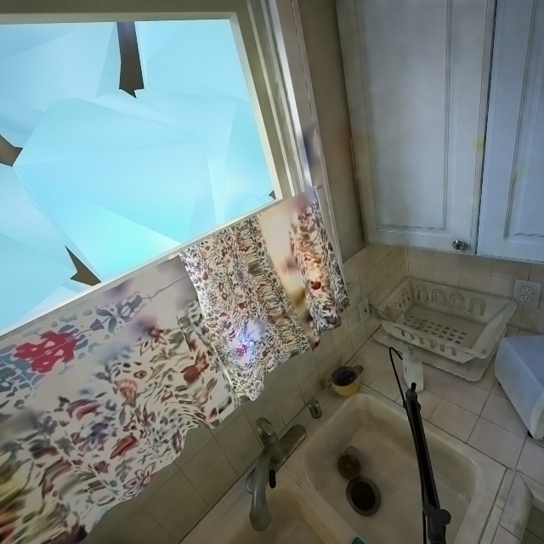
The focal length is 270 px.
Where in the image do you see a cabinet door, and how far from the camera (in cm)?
(427,57), 66.6 cm

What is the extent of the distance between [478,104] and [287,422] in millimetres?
1122

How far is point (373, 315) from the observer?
1205 mm

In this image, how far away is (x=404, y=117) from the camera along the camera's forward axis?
0.768 m

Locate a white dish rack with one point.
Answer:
(495, 312)

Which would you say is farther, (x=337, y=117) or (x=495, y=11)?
(x=337, y=117)

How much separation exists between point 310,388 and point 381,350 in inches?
14.92

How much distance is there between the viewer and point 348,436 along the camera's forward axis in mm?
1070

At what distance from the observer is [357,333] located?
119.8cm

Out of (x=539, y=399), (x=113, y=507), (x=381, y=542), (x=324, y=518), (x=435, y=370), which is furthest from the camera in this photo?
(x=435, y=370)

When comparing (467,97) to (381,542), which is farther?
(381,542)

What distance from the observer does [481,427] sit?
0.836 m

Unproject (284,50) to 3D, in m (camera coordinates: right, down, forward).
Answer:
(0.031, -0.560, 0.677)

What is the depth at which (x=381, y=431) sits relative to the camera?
106.2 centimetres

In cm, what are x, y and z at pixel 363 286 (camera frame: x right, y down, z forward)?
(39.4, 6.4, 115.2)

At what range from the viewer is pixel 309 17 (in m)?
0.729

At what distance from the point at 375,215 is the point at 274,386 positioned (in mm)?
713

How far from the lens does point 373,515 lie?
87.7 cm

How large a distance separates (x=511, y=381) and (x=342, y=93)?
1.046 metres
